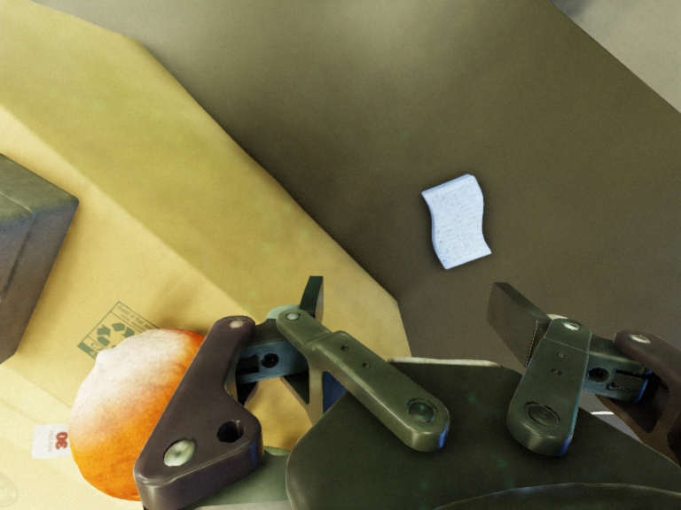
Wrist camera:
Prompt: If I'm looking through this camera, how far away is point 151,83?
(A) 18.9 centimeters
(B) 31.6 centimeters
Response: (B) 31.6 centimeters

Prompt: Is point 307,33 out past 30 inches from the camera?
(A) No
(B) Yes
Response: (A) No

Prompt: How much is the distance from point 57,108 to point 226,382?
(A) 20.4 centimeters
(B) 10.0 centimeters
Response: (A) 20.4 centimeters

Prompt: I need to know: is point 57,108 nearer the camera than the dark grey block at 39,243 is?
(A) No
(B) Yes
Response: (A) No

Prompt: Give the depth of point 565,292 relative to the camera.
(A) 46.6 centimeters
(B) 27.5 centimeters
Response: (A) 46.6 centimeters

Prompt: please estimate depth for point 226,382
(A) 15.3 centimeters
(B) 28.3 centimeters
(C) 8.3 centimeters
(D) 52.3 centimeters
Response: (C) 8.3 centimeters

